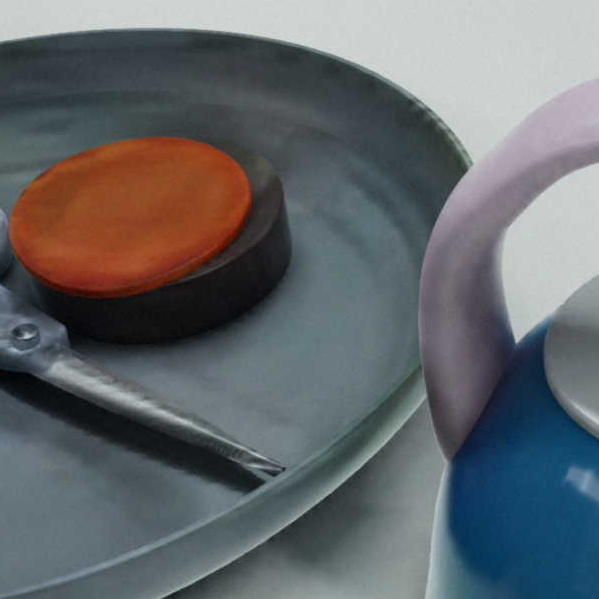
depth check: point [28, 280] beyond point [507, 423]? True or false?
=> True.
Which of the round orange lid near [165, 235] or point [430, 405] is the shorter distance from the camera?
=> point [430, 405]
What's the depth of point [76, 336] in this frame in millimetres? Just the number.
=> 494
